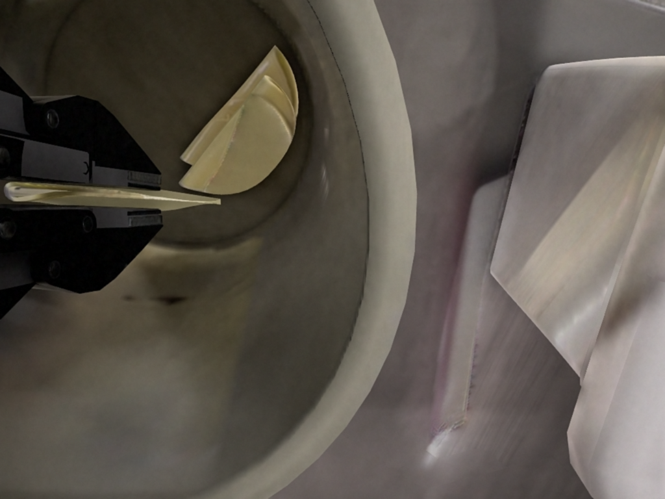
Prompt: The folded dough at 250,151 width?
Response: About 40 millimetres across.

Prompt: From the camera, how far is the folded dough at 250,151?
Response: Estimated at 275 millimetres.

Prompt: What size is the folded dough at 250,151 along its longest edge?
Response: Looks like 78 millimetres.

